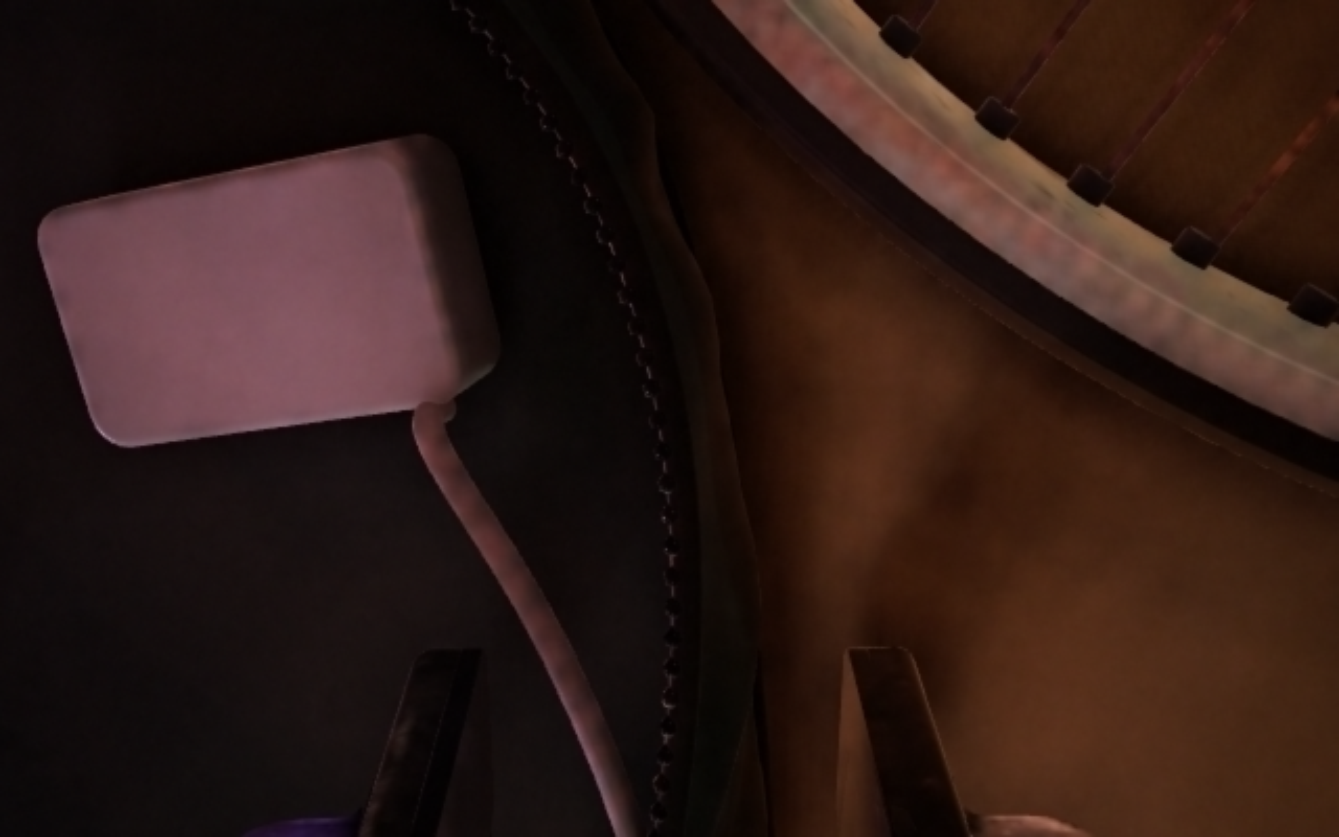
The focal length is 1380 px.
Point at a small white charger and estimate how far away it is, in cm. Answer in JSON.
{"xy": [193, 323], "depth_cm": 14.2}
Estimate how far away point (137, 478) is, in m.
0.17
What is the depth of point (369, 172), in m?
0.13
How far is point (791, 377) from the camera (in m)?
0.14
